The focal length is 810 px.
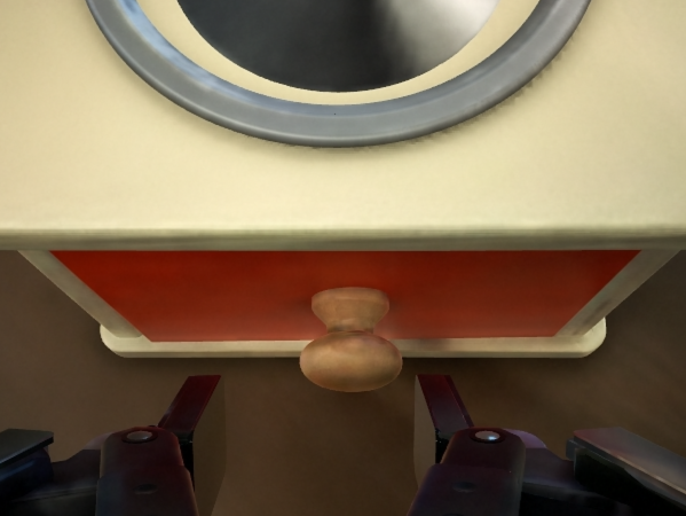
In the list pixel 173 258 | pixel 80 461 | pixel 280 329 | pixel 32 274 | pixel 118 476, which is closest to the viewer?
pixel 118 476

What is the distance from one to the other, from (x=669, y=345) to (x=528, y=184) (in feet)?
0.425

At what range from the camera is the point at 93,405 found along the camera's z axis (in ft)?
0.767

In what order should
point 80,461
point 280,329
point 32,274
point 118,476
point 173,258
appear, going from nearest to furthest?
point 118,476
point 80,461
point 173,258
point 280,329
point 32,274

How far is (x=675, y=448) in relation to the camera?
229mm

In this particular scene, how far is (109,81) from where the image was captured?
140 mm

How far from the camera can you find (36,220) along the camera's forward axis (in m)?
0.132

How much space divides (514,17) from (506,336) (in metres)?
0.108

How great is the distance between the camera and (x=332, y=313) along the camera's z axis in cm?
18.1

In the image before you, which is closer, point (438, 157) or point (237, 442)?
point (438, 157)

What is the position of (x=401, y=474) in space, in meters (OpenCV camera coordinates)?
(0.016, 0.061, 0.227)

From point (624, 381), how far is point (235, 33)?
0.156 meters

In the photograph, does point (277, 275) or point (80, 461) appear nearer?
point (80, 461)

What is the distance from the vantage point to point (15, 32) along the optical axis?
5.65 inches

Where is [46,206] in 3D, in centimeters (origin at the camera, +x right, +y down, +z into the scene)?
(-4.9, -0.8, 13.3)

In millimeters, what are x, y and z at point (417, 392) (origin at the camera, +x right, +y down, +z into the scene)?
(16, 28, 169)

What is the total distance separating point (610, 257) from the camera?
0.163 meters

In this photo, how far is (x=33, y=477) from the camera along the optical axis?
0.390 feet

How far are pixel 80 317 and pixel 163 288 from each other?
77mm

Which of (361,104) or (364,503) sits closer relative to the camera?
(361,104)

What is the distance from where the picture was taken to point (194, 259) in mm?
158

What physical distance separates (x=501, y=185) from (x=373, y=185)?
2.1 centimetres

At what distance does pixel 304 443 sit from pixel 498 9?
0.135m
